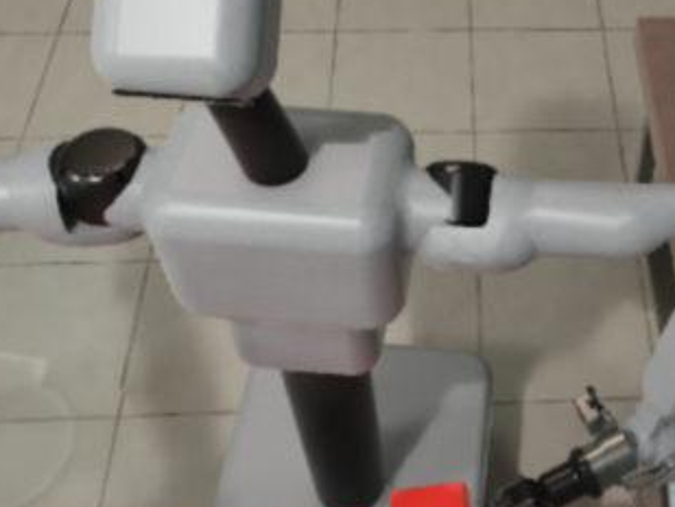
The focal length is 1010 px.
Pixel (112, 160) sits 1194 millimeters from the camera.
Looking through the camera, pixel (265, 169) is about 1105 millimeters away.
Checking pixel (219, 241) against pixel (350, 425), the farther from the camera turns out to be pixel (350, 425).
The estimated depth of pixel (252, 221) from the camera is 1127 millimeters.
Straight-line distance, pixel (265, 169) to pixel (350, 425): 614 millimeters.
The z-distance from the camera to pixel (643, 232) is 1071 millimeters.
